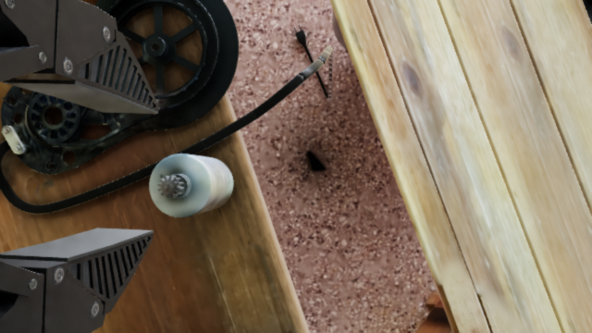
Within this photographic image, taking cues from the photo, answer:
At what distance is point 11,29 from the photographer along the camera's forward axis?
0.359 feet

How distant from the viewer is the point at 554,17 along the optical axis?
0.61 m

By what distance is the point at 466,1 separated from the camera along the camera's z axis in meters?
0.62

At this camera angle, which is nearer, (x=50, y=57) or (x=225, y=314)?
(x=50, y=57)

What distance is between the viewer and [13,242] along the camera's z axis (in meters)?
0.30

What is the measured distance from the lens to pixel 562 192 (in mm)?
603

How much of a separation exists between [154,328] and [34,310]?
0.19m

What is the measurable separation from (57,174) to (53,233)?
0.139 feet

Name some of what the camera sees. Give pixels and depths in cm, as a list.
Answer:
- silver electric motor (190, 175): 23.2 cm
- long black cord (240, 122): 29.0 cm

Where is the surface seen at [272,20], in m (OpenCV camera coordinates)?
(-0.059, -0.366, 1.061)

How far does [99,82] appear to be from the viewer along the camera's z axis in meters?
0.15

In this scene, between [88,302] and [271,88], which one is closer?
[88,302]

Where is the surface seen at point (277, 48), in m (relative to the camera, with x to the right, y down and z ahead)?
(-0.045, -0.295, 1.058)

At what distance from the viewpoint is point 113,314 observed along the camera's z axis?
0.977ft

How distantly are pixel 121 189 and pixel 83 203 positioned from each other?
0.097ft

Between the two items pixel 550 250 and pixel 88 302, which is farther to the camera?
pixel 550 250

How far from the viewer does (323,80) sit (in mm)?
1049

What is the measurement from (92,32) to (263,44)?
954mm
